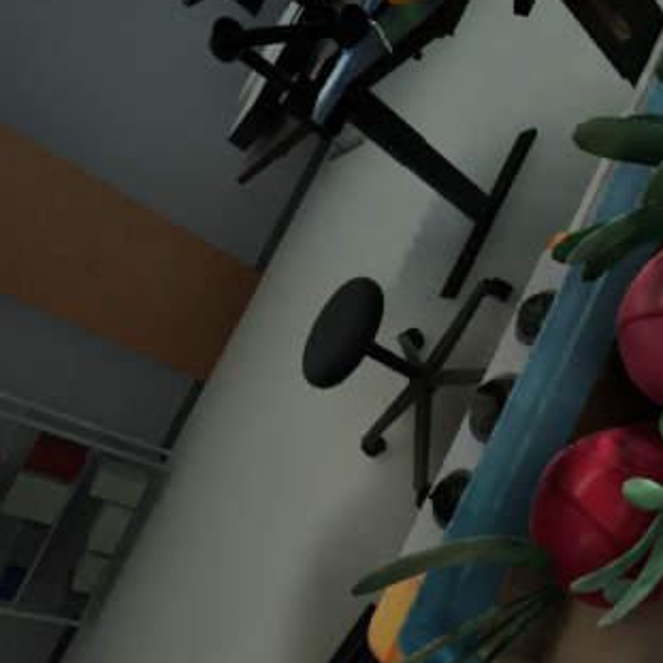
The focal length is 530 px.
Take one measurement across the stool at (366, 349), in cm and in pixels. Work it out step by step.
Physical size: about 37.2 cm
Edges: (313, 324), (443, 385)
Size in pixels = sqrt((443 - 313)^2 + (385 - 324)^2) = 144 px
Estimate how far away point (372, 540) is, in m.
1.508
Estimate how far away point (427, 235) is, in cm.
207.1
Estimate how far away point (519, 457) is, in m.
0.184
